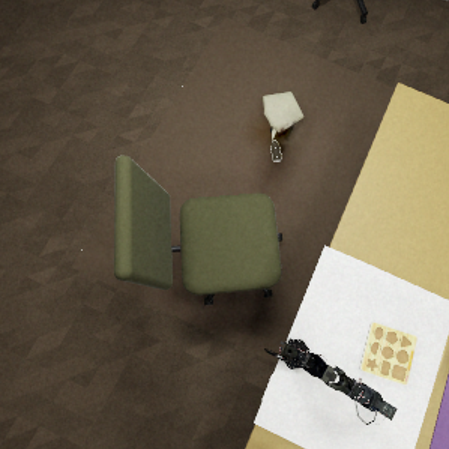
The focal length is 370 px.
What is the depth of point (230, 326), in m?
2.089
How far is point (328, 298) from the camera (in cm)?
141.6
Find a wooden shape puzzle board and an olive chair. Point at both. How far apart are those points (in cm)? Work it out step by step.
Wooden shape puzzle board: pixel (391, 361), depth ~ 135.6 cm
Olive chair: pixel (239, 242), depth ~ 173.4 cm
Offset in the image plane ~ 73.6 cm
Depth offset = 173.4 - 135.6 = 37.8 cm
Straight-line distance = sqrt(offset in the image plane**2 + depth offset**2) = sqrt(73.6**2 + 37.8**2) = 82.7 cm
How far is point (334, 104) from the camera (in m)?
2.510
